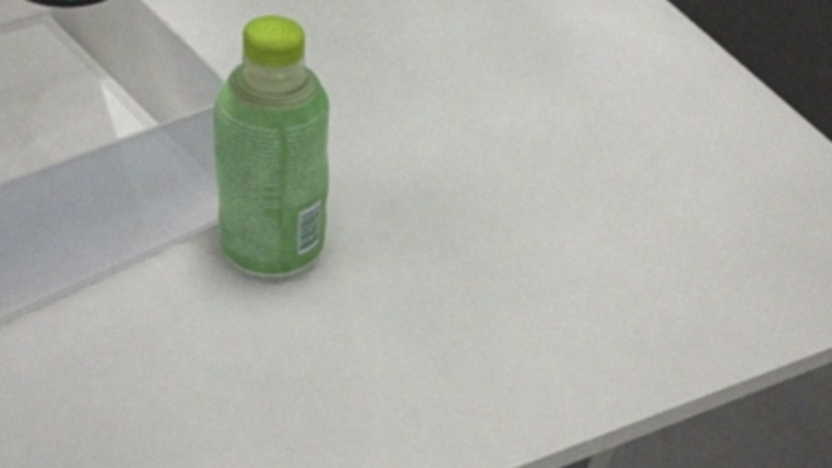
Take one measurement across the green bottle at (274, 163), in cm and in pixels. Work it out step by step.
Actual span ≈ 6.1 cm
Edge pixels: (215, 162), (328, 165)
Span in pixels = √((328 − 215)² + (165 − 162)²) = 113 px
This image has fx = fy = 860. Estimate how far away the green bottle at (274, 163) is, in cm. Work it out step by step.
Depth = focal length × actual span ÷ span in pixels = 860 × 6.1 ÷ 113 = 46.4 cm
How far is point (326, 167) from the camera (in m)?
0.481
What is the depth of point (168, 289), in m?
0.493
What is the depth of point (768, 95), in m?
0.730
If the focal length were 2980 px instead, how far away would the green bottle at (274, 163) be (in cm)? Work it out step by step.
Depth = focal length × actual span ÷ span in pixels = 2980 × 6.1 ÷ 113 = 160.9 cm
